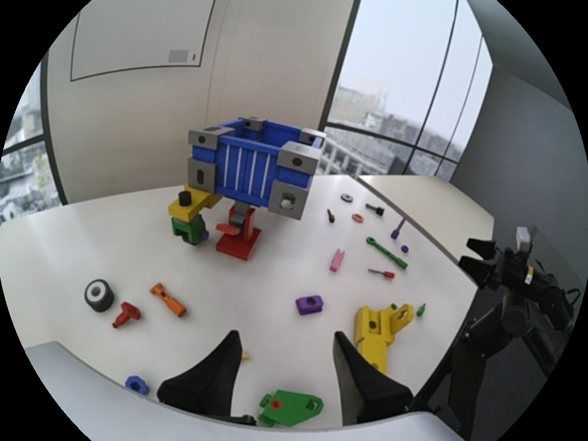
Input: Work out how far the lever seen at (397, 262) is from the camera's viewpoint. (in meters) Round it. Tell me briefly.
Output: I'd estimate 0.48 metres.
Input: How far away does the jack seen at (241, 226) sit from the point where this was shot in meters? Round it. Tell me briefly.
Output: That's 0.39 metres.
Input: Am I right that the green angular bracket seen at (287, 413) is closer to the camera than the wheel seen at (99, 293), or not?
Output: Yes.
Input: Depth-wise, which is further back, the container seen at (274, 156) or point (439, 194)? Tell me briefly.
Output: Point (439, 194) is further.
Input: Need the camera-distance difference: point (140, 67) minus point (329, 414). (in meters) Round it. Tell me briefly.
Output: 0.32 metres behind.
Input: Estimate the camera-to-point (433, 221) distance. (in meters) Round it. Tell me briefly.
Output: I'd estimate 0.77 metres.
